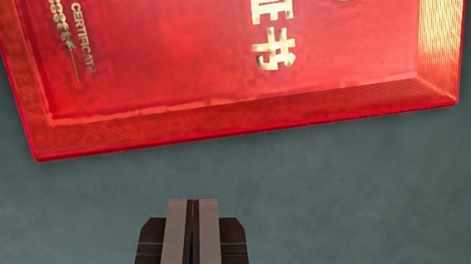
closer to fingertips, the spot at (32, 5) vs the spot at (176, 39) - the spot at (176, 39)
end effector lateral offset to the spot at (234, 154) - right: 0.7 inches
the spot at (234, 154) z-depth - 10.8 inches
